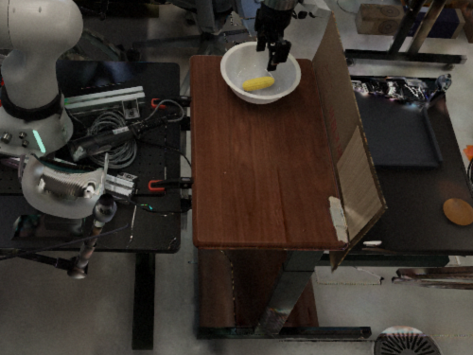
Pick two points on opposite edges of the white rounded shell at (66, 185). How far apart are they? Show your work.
Real size ≈ 17.0 cm
Endpoints: (21, 186), (104, 185)
Apparent size = √((104 − 21)² + (186 − 185)²) = 83 px
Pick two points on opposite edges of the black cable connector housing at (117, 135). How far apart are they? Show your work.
Real size ≈ 25.1 cm
Endpoints: (70, 152), (167, 119)
Apparent size = √((167 − 70)² + (152 − 119)²) = 102 px
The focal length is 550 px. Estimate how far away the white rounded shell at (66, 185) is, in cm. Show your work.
Depth = focal length × real size ÷ apparent size = 550 × 17.0 ÷ 83 = 112.7 cm
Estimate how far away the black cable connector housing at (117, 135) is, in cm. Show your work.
Depth = focal length × real size ÷ apparent size = 550 × 25.1 ÷ 102 = 135.3 cm
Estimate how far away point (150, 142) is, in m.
1.400
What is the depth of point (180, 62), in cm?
262.6
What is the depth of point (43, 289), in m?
1.932
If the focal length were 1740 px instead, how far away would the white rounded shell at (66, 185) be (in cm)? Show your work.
Depth = focal length × real size ÷ apparent size = 1740 × 17.0 ÷ 83 = 356.4 cm
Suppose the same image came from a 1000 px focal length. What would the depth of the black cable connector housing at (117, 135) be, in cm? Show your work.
Depth = focal length × real size ÷ apparent size = 1000 × 25.1 ÷ 102 = 246.1 cm
